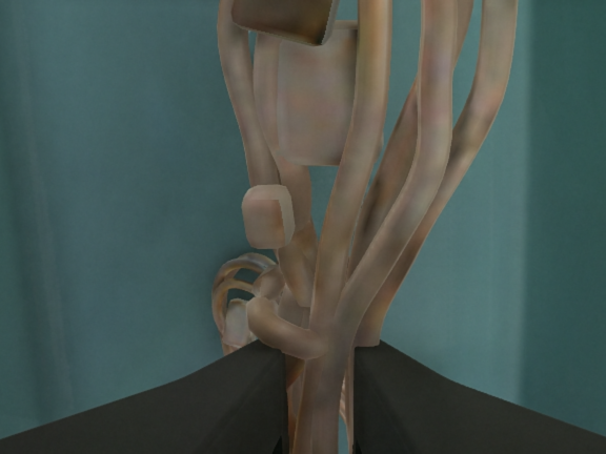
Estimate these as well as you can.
In the actual world, the orange-beige cable at (320, 106) is how far from the surface at (562, 204) (metres)? Around 0.193 m.
Is the surface at (577, 281) nearer to the point the photo was taken from than the orange-beige cable at (320, 106)? No.
For this image, determine the depth of the surface at (304, 350). Use metres. Around 0.090 m.
How far does the camera sit from the surface at (132, 73) (metres)? Around 0.273 m.
Please tell me the depth of the surface at (277, 302) as seen from the camera. Use metres. Around 0.285 m.
What's the range from the camera to the surface at (562, 204) (metres)? Around 0.261 m.
